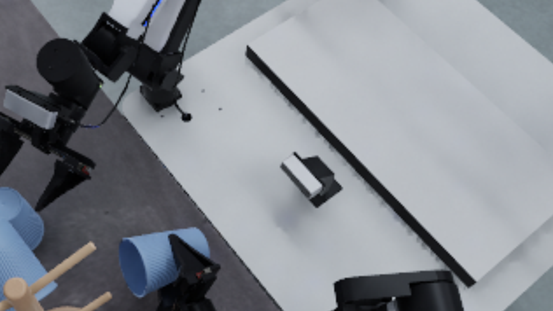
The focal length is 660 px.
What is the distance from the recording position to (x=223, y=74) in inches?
47.39

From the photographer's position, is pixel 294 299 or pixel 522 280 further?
pixel 522 280

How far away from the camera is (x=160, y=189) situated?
1.077 metres

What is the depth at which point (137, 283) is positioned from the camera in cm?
89.8

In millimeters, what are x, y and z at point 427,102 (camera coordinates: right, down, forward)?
(263, -94, 1193)

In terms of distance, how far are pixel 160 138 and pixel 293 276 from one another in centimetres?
32.5

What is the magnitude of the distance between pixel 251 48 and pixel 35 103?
0.487 meters

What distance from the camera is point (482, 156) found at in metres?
1.155

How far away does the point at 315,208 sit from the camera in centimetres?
110.2

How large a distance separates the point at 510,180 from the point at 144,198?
1.985 feet

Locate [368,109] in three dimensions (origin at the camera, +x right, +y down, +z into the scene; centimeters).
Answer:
(15.8, -8.1, 117.0)

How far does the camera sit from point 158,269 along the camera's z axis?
2.794ft

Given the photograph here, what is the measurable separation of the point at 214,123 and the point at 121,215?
235 millimetres

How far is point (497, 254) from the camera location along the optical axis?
3.522 feet

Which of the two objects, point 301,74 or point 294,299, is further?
point 301,74

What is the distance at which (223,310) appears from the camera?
997 millimetres

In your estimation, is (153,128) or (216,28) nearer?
(153,128)
